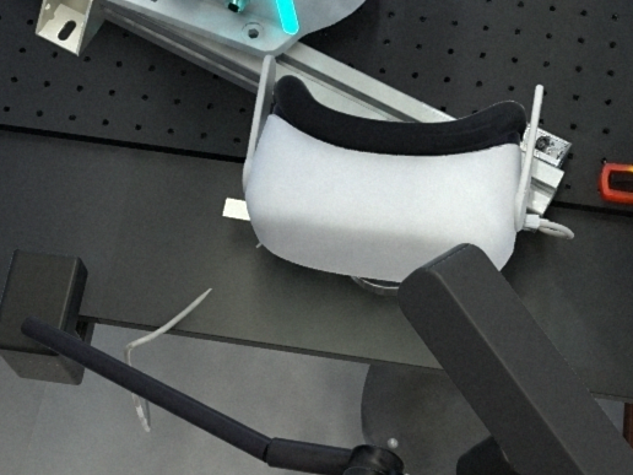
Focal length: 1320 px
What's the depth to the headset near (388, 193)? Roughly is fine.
83 centimeters

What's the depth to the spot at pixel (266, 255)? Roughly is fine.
99 centimeters

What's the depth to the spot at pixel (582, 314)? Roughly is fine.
97 centimeters

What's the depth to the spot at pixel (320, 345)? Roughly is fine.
96 centimeters

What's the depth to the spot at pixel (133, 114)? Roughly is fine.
102 centimeters

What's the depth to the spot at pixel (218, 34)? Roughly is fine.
98 centimeters

